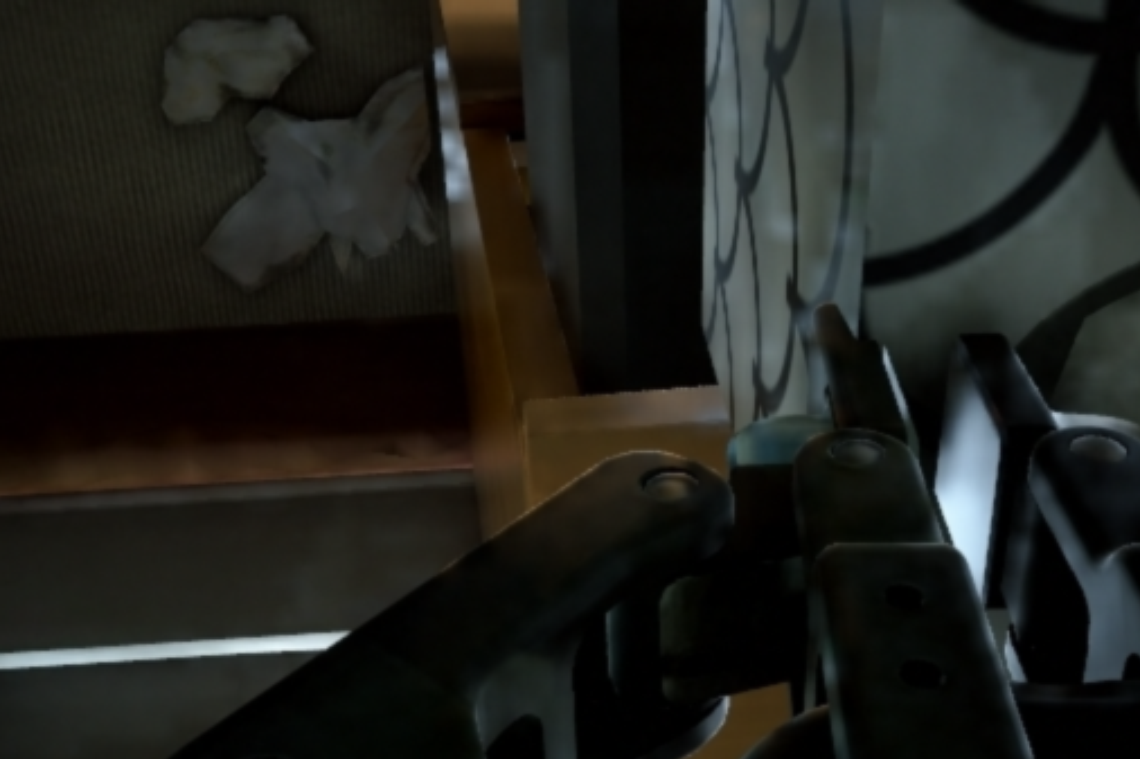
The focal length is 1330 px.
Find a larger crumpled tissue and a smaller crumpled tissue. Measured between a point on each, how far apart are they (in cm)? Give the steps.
Larger crumpled tissue: at (264, 230), depth ≈ 105.7 cm
Smaller crumpled tissue: at (194, 70), depth ≈ 97.9 cm
Gap in the image plane ≈ 11.1 cm
Depth gap = 105.7 - 97.9 = 7.8 cm
Straight-line distance = √(gap in the image plane² + depth gap²) = √(11.1² + 7.8²) = 13.6 cm
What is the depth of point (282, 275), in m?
1.100
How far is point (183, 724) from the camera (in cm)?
94.9
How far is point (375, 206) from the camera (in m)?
1.020
